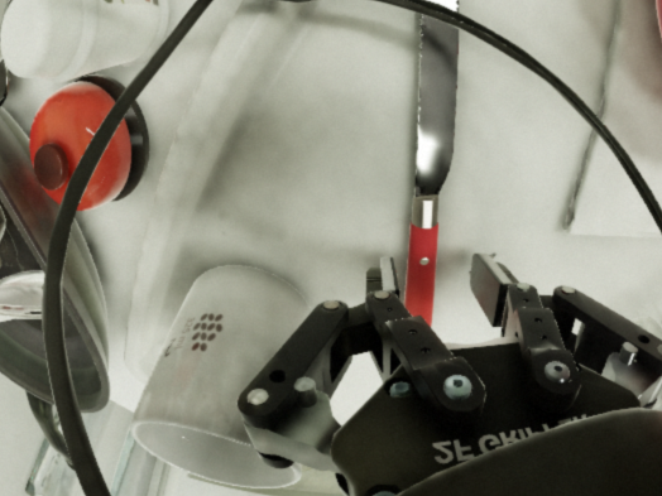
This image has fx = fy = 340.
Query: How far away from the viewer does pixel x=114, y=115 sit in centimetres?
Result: Around 7.4 cm.
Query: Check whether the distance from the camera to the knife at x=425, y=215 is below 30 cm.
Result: Yes.
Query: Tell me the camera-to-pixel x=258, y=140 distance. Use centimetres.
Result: Around 14.4 cm.
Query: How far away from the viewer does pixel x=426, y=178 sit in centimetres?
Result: Around 14.3 cm.
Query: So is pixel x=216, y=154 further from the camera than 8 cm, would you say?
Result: Yes.
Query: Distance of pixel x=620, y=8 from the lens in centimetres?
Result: Around 8.4 cm.
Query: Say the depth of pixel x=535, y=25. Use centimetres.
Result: Around 10.2 cm.
